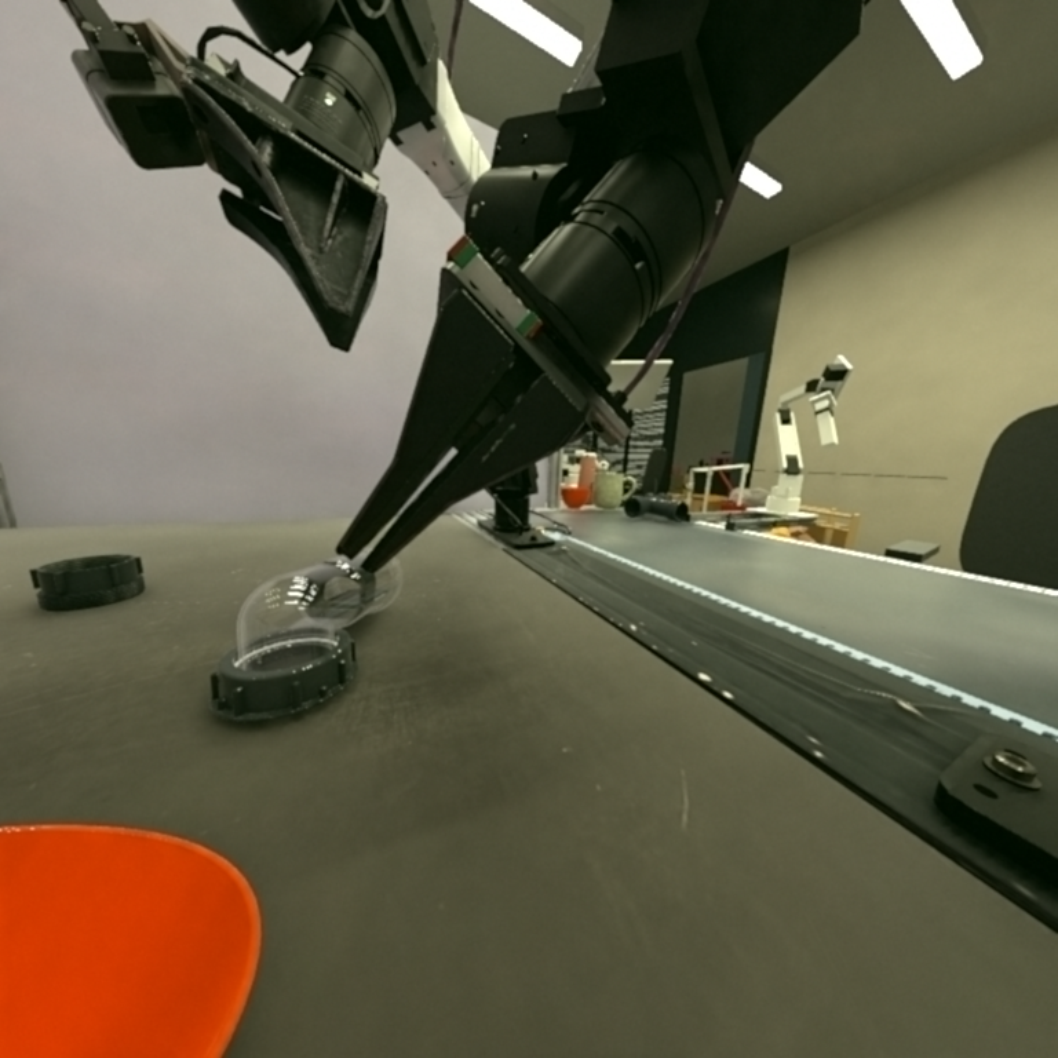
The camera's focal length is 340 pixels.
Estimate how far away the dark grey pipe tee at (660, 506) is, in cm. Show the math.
True span ≈ 15.2 cm
Endpoints: (624, 503), (688, 510)
Span in the image = √((688 − 624)² + (510 − 503)²) = 64 px
Depth = focal length × true span ÷ span in the image = 340 × 15.2 ÷ 64 = 80.8 cm
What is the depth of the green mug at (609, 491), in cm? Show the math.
True span ≈ 12.0 cm
Endpoints: (592, 491), (633, 491)
Span in the image = 633 − 592 = 41 px
Depth = focal length × true span ÷ span in the image = 340 × 12.0 ÷ 41 = 99.5 cm
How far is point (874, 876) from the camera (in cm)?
11.3
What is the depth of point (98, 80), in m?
0.184
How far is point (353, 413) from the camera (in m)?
0.738
